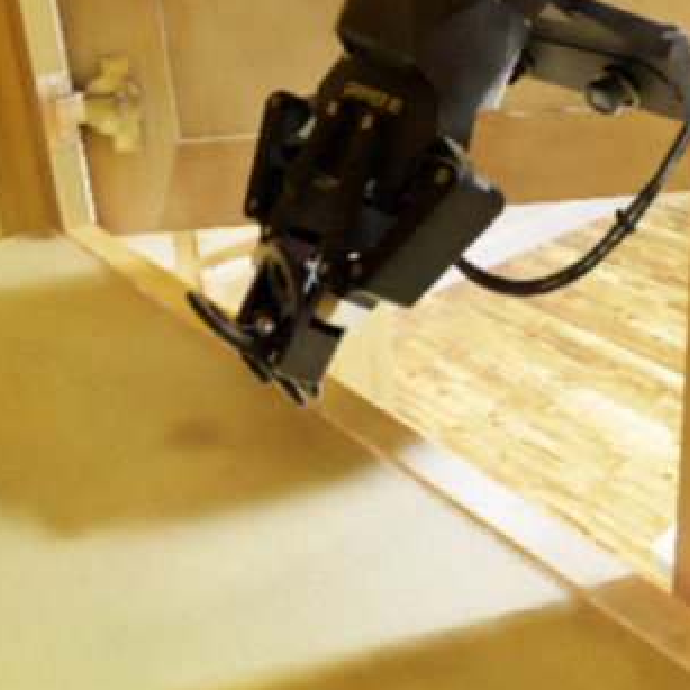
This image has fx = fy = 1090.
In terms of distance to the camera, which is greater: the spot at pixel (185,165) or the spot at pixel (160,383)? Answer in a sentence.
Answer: The spot at pixel (185,165) is more distant.
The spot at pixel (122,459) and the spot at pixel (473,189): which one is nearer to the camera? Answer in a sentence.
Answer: The spot at pixel (473,189) is closest.
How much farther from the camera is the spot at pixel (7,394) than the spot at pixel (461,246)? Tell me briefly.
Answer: Something like 109 mm.
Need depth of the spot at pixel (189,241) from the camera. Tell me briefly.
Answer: Looks like 2221 mm.
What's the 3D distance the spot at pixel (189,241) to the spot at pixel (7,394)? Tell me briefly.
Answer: Estimated: 1749 mm.
